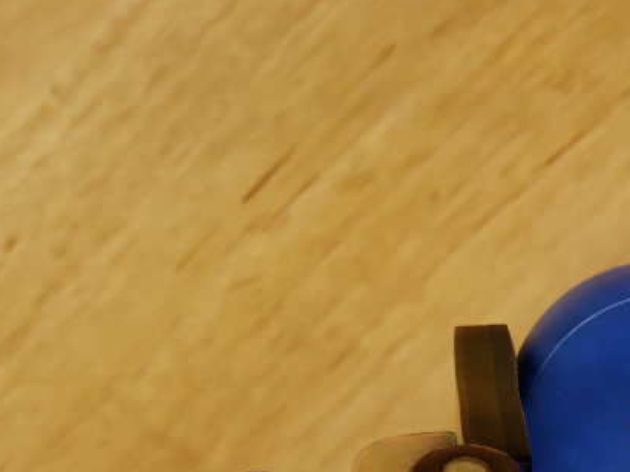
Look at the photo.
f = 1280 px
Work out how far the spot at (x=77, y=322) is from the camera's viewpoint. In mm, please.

About 244 millimetres.

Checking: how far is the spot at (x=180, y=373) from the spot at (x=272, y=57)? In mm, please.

About 64 millimetres.

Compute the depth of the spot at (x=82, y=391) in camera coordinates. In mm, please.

About 249 millimetres.

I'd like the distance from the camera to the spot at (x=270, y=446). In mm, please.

About 251 millimetres.

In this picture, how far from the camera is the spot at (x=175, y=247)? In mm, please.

About 238 millimetres.

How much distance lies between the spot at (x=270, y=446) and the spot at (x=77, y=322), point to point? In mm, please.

About 44 millimetres.

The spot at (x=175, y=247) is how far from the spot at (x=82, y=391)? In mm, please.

About 35 millimetres.

